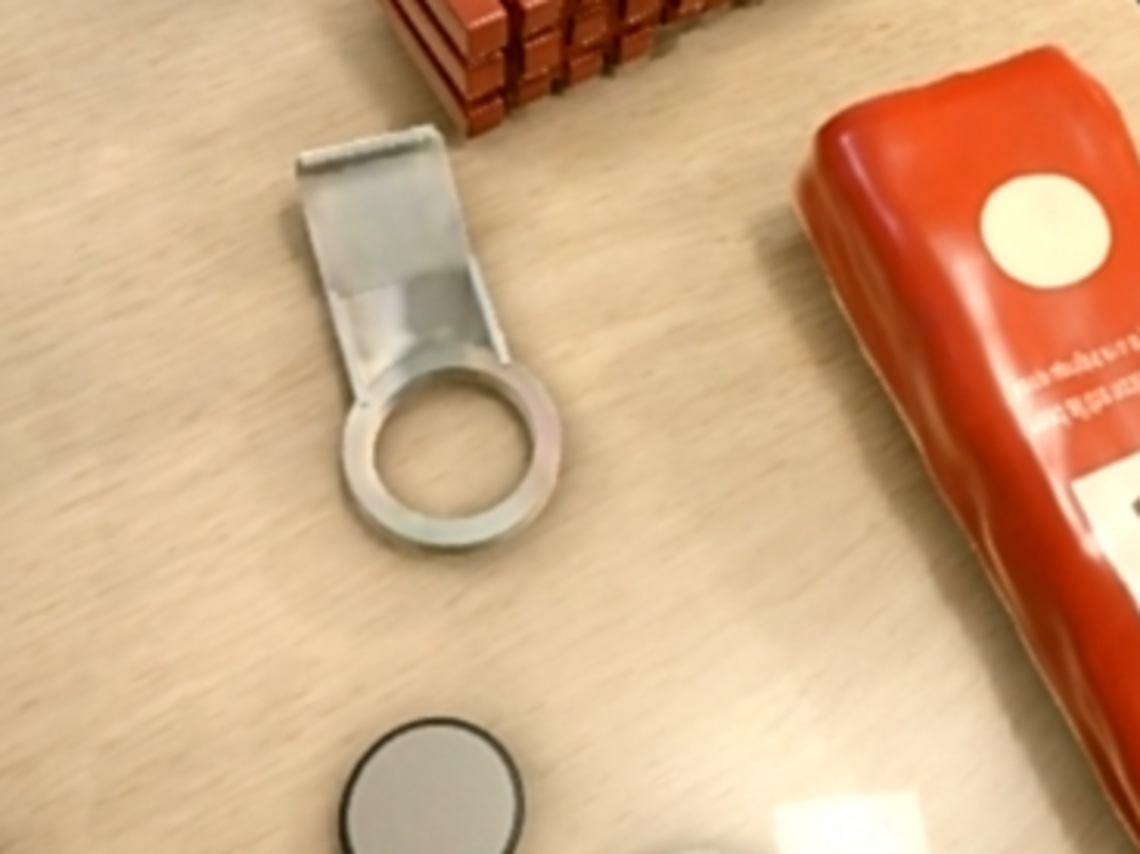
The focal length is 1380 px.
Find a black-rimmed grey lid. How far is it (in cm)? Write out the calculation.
Location: (442, 812)
Endpoints: (339, 816), (524, 816)
Size in pixels = 524 - 339 = 185 px
Actual size ≈ 4.9 cm
Depth = focal length * actual size / size in pixels = 1380 * 4.9 / 185 = 36.6 cm
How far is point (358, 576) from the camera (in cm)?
41.3
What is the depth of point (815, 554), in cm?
43.9
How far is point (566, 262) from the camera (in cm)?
47.7
